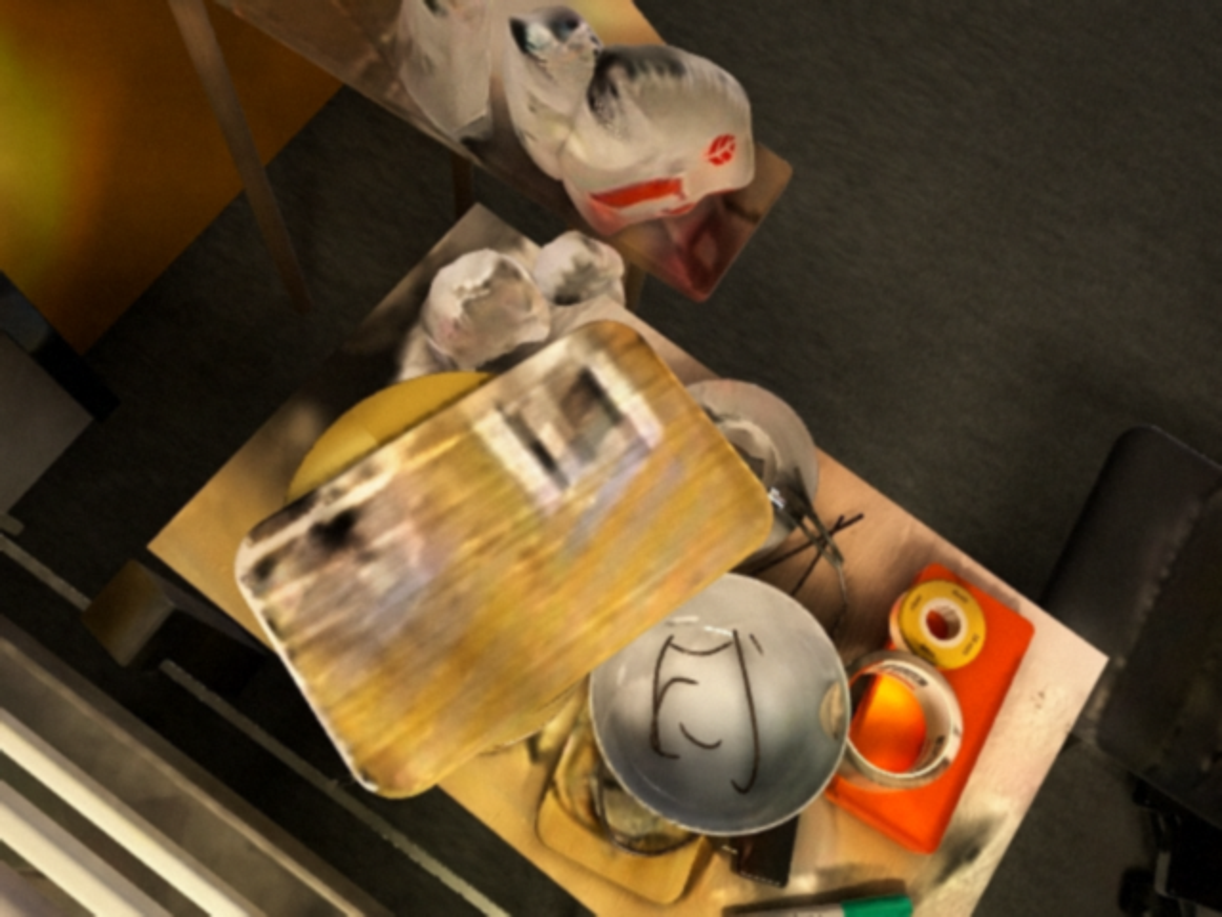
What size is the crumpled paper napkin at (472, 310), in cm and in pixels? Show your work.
Physical size: about 10.1 cm
Edges: (424, 331), (538, 283)
Apparent size = sqrt((538 - 424)^2 + (331 - 283)^2) = 124 px
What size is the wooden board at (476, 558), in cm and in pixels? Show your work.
Physical size: about 23.9 cm
Edges: (299, 687), (694, 401)
Apparent size = sqrt((694 - 299)^2 + (687 - 401)^2) = 488 px
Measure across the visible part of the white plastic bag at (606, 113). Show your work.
Physical size: about 21.6 cm
Edges: (515, 132), (742, 87)
Apparent size = sqrt((742 - 515)^2 + (132 - 87)^2) = 231 px
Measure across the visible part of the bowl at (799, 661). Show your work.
Physical size: about 17.8 cm
Edges: (626, 791), (832, 641)
Apparent size = sqrt((832 - 626)^2 + (791 - 641)^2) = 255 px
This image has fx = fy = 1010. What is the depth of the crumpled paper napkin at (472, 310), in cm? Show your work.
Distance = focal length * physical size / apparent size = 1010 * 10.1 / 124 = 82.3 cm
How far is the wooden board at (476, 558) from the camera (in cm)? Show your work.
Distance = focal length * physical size / apparent size = 1010 * 23.9 / 488 = 49.5 cm
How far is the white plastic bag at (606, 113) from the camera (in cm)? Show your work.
Distance = focal length * physical size / apparent size = 1010 * 21.6 / 231 = 94.4 cm
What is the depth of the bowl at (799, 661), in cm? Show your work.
Distance = focal length * physical size / apparent size = 1010 * 17.8 / 255 = 70.5 cm
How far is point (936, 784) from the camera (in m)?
0.737
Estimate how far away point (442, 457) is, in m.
0.505
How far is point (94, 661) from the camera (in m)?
1.602
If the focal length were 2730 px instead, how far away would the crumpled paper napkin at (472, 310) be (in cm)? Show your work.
Distance = focal length * physical size / apparent size = 2730 * 10.1 / 124 = 222.4 cm
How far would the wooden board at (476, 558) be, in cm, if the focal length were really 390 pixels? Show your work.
Distance = focal length * physical size / apparent size = 390 * 23.9 / 488 = 19.1 cm
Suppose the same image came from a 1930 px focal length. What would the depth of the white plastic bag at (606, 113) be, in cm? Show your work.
Distance = focal length * physical size / apparent size = 1930 * 21.6 / 231 = 180.5 cm
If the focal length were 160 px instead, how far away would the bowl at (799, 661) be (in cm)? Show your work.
Distance = focal length * physical size / apparent size = 160 * 17.8 / 255 = 11.2 cm
